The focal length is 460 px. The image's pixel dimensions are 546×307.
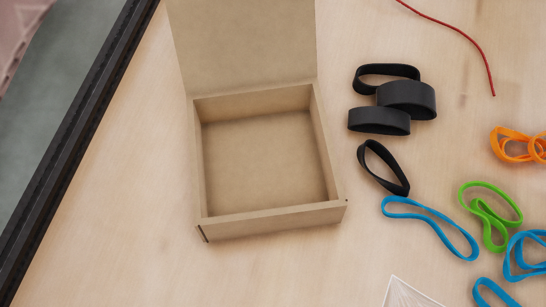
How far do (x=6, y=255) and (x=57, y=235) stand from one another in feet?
0.115

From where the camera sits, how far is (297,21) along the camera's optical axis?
0.331 meters

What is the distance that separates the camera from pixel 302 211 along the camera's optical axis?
0.309m

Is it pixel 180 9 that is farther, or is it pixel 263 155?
pixel 263 155

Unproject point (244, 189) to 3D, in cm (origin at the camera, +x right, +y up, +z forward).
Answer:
(-2.2, -2.8, 35.8)

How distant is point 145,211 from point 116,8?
4.790 ft

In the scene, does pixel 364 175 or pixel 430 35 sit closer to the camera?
pixel 364 175

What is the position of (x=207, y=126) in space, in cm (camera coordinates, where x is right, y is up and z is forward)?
(-5.5, 2.3, 38.3)

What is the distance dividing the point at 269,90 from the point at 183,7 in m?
0.087

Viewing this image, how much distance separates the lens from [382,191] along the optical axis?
0.360m

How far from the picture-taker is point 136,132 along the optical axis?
386 mm

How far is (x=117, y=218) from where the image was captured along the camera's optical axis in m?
0.353

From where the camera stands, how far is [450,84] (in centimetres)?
40.2

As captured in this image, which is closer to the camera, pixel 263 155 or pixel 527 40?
pixel 263 155

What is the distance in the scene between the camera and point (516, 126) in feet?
1.256

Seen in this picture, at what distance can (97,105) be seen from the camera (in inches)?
14.94

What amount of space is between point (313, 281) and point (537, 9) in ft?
1.114
